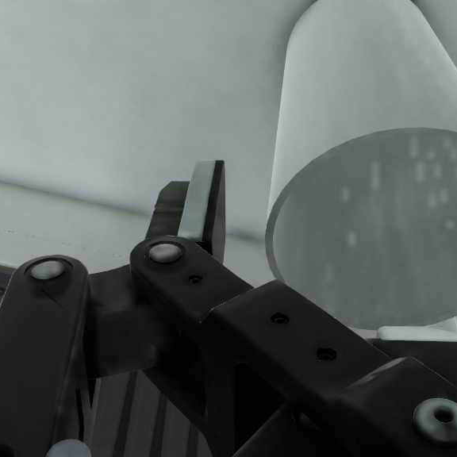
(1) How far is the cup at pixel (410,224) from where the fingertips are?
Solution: 4.5 cm
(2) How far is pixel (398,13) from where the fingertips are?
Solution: 6.5 cm
